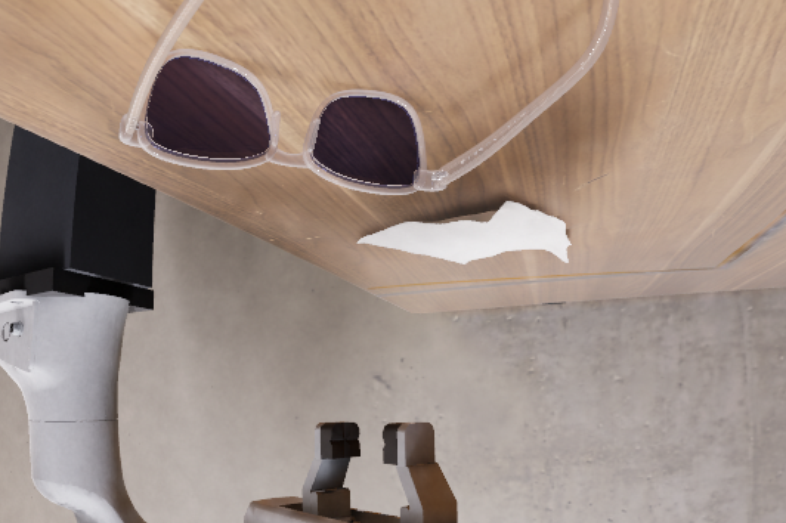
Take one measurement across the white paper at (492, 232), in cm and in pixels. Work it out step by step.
Physical size ≈ 17.1 cm
Opposite edges: (372, 234), (565, 231)
Size in pixels = √((565 - 372)² + (234 - 231)²) = 193 px
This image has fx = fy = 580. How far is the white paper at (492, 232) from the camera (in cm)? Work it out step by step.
Distance from the camera = focal length · physical size / size in pixels = 580 · 17.1 / 193 = 51.4 cm
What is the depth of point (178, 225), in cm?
118.3
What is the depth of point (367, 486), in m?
1.03
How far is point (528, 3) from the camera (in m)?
0.18
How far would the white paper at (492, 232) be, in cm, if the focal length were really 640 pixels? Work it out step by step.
Distance from the camera = focal length · physical size / size in pixels = 640 · 17.1 / 193 = 56.7 cm
